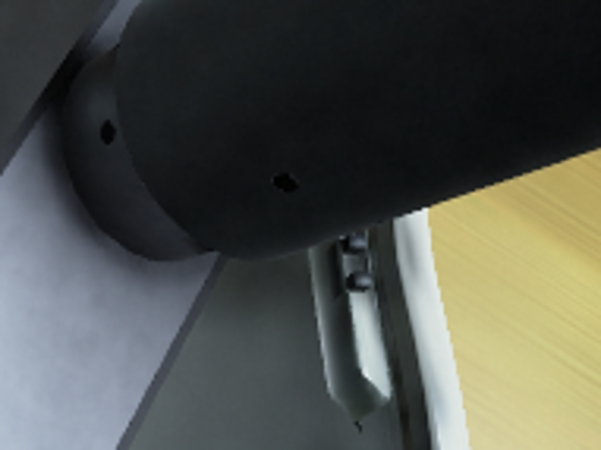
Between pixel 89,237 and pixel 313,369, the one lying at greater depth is pixel 313,369.
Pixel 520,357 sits 0.677 m from the camera.
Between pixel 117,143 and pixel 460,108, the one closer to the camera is pixel 460,108.
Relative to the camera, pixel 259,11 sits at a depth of 0.197 m.
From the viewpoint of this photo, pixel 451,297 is 0.676 m away.
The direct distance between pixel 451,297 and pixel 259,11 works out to 0.488 m.
